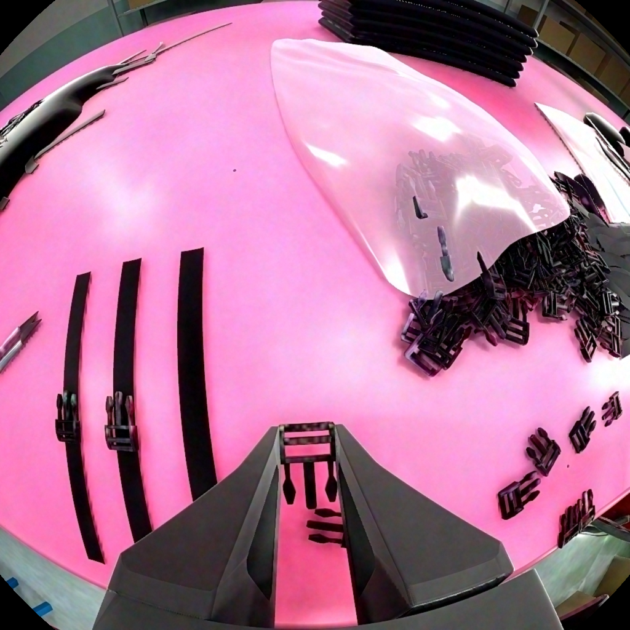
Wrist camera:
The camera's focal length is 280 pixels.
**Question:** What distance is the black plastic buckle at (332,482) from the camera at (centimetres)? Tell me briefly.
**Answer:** That's 9.5 centimetres.

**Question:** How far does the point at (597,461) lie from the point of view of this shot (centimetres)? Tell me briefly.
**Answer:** It's about 12.6 centimetres away.

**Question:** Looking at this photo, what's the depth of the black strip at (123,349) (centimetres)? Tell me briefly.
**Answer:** That's 14.8 centimetres.

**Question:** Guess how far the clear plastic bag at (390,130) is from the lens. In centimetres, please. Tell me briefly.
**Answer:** The camera is 17.0 centimetres from the clear plastic bag at (390,130).

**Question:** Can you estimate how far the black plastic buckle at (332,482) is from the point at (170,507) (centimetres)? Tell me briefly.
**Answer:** Somewhere around 10.5 centimetres.

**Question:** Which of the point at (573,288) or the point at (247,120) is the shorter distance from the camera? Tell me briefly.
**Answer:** The point at (573,288) is nearer.

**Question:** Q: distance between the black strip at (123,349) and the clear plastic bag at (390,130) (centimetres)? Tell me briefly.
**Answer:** 23.7 centimetres or so.

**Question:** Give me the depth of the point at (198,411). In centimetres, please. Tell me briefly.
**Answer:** Looks like 13.8 centimetres.

